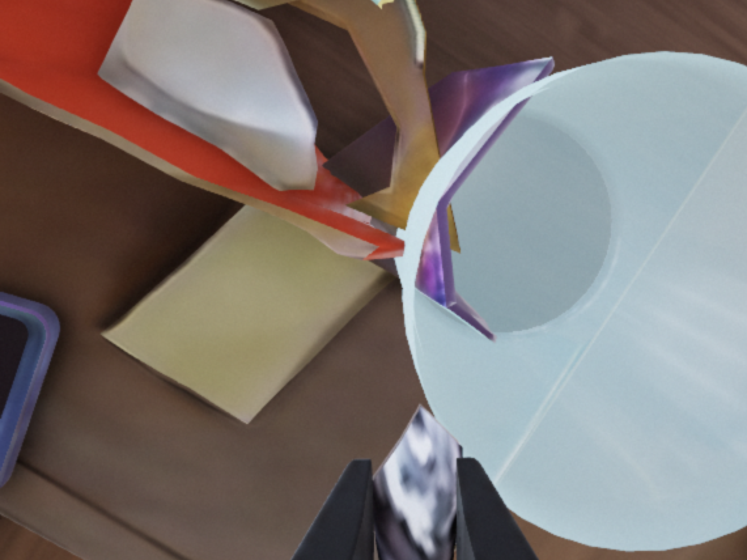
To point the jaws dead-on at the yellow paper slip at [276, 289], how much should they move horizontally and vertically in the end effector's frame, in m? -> 0.06 m to the left; 0.07 m down.
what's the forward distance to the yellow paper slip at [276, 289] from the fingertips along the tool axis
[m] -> 0.17 m.
